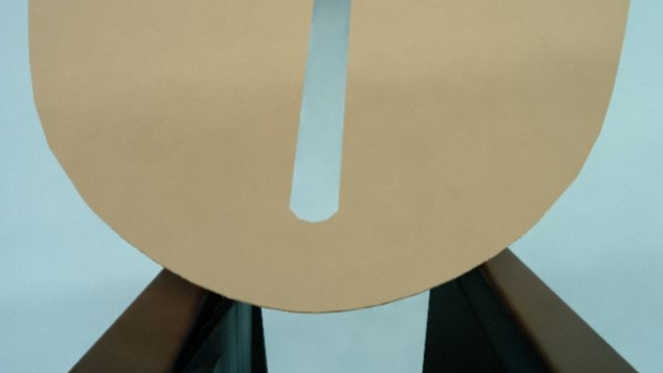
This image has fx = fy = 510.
the spot at pixel x=650, y=122 range from camera ... 17.5 centimeters
est. distance the spot at pixel x=97, y=112 to the spot at pixel x=650, y=122 ... 18.5 centimeters
the spot at pixel x=17, y=128 compared to the spot at pixel x=116, y=0, nearer ... The spot at pixel x=116, y=0
